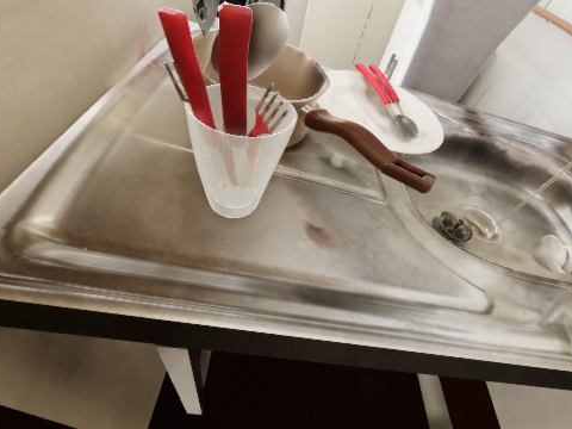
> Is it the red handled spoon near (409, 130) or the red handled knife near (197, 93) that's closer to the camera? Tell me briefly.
The red handled knife is the nearer one.
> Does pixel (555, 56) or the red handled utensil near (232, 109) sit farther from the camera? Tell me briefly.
Pixel (555, 56), it's more distant.
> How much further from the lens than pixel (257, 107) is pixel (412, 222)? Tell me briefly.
13.8 centimeters more distance.
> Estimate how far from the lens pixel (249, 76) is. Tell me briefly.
The camera is 19.9 centimeters from pixel (249, 76).
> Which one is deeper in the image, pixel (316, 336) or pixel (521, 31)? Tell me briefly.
It's pixel (521, 31).
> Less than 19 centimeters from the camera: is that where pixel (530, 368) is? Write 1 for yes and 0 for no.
0
